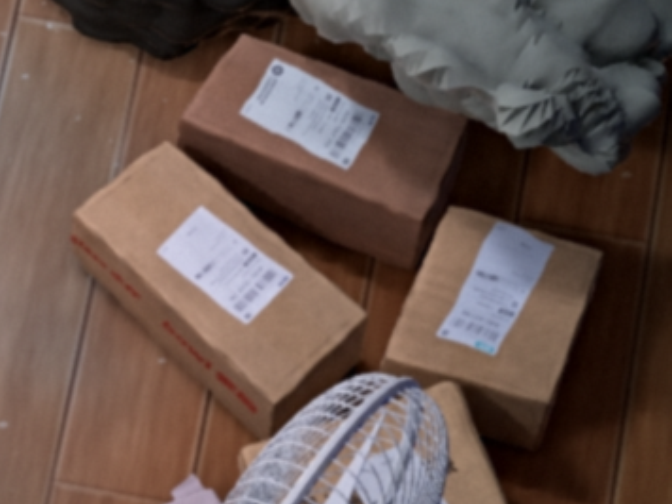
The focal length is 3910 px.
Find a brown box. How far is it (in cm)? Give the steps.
Location: (504, 323)
Edge pixels: (408, 295), (569, 353)
Span in pixels = √((569 - 408)² + (353 - 295)²) = 171 px
Physical span ≈ 18.4 cm
Depth = focal length · physical span / span in pixels = 3910 · 18.4 / 171 = 420.7 cm
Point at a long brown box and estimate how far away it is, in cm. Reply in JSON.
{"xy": [184, 219], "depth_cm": 426.3}
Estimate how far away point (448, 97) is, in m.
4.111
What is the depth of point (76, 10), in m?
4.469
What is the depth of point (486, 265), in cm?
423.3
